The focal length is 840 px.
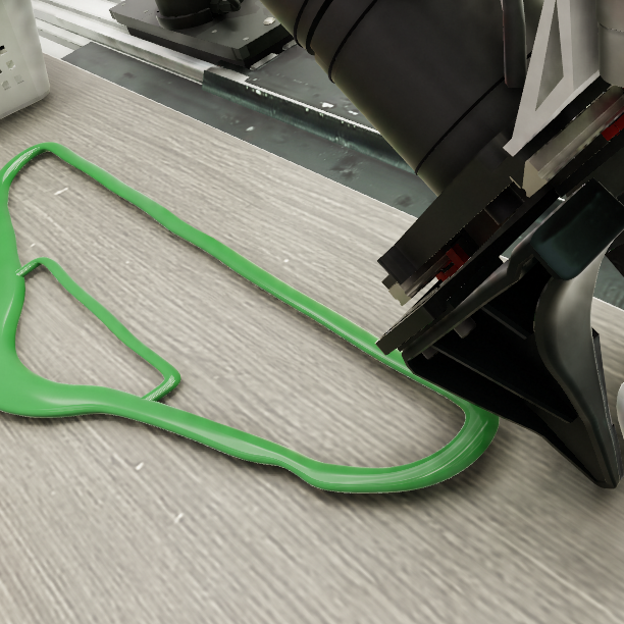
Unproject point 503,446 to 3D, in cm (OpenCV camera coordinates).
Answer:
(6.7, 4.7, 29.1)

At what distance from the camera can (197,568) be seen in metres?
0.291

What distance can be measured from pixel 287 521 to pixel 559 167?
165mm

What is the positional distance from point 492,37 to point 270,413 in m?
0.178

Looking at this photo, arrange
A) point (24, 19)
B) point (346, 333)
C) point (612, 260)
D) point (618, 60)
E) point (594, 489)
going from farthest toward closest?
point (24, 19) → point (346, 333) → point (612, 260) → point (594, 489) → point (618, 60)

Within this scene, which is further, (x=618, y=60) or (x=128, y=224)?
(x=128, y=224)

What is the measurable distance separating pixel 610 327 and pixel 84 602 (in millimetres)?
217

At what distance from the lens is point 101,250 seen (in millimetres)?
464

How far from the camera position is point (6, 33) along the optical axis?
0.596 meters

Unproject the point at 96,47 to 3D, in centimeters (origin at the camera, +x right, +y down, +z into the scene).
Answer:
(-18.6, -22.8, 73.4)

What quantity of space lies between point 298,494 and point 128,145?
1.060ft

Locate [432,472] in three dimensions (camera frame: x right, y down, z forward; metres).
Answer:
(0.040, 0.054, 0.279)

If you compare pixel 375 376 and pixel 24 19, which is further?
pixel 24 19

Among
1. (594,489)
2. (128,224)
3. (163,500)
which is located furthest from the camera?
(128,224)

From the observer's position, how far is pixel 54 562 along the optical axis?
1.022 ft

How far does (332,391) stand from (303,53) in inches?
12.63

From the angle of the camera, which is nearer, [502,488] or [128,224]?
[502,488]

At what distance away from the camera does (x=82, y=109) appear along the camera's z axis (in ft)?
2.015

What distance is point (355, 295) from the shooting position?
37.4 cm

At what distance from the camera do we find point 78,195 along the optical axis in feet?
1.702

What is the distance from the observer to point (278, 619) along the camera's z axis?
26.7 cm

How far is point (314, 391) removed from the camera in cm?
33.8

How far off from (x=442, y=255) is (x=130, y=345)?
0.181 m
